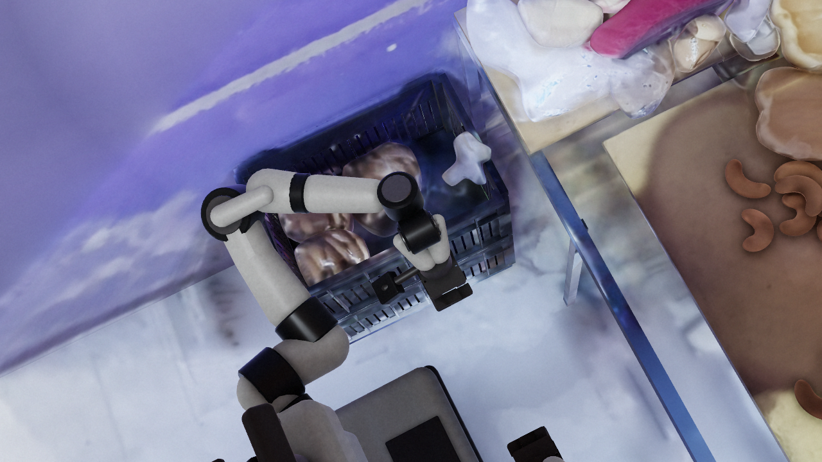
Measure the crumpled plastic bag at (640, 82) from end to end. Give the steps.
Physical size ≈ 13.4 cm
Edge pixels: (610, 94), (675, 70)
Size in pixels = sqrt((675 - 610)^2 + (94 - 70)^2) = 69 px
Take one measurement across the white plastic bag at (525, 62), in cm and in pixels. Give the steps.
Physical size ≈ 29.0 cm
Edge pixels: (467, 32), (597, 100)
Size in pixels = sqrt((597 - 467)^2 + (100 - 32)^2) = 147 px
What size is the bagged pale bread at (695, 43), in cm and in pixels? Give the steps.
Physical size ≈ 12.3 cm
Edge pixels: (675, 64), (720, 18)
Size in pixels = sqrt((720 - 675)^2 + (64 - 18)^2) = 64 px
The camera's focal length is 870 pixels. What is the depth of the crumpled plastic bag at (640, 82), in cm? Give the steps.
Depth = focal length * physical size / size in pixels = 870 * 13.4 / 69 = 169.0 cm
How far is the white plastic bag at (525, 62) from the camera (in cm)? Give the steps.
Depth = focal length * physical size / size in pixels = 870 * 29.0 / 147 = 171.6 cm
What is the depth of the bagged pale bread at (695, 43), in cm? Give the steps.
Depth = focal length * physical size / size in pixels = 870 * 12.3 / 64 = 167.2 cm
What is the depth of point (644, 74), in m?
1.698
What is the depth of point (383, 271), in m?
2.007
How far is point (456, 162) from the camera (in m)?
1.941
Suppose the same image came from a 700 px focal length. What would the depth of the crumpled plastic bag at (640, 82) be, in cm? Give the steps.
Depth = focal length * physical size / size in pixels = 700 * 13.4 / 69 = 135.9 cm
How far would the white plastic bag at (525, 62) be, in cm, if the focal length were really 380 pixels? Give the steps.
Depth = focal length * physical size / size in pixels = 380 * 29.0 / 147 = 75.0 cm
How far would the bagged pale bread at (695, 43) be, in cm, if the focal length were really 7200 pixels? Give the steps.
Depth = focal length * physical size / size in pixels = 7200 * 12.3 / 64 = 1383.8 cm
